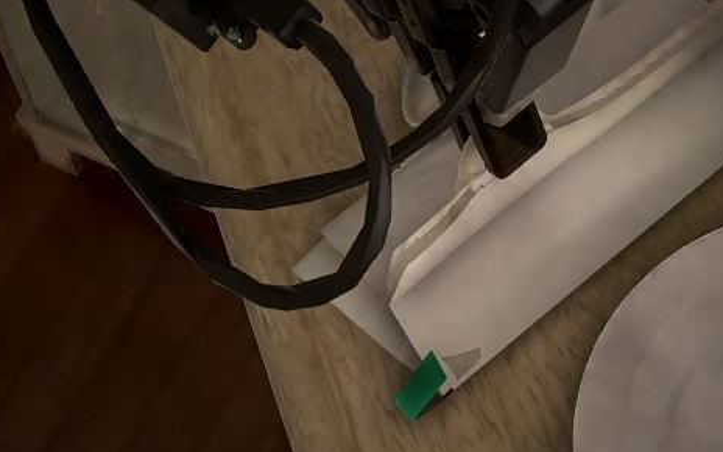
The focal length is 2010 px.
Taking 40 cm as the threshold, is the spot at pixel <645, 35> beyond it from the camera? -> yes
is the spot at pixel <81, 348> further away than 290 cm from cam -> no
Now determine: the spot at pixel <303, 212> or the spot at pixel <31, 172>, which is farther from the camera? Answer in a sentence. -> The spot at pixel <31, 172> is the farther one.
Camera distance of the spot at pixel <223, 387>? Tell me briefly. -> Roughly 167.4 cm.
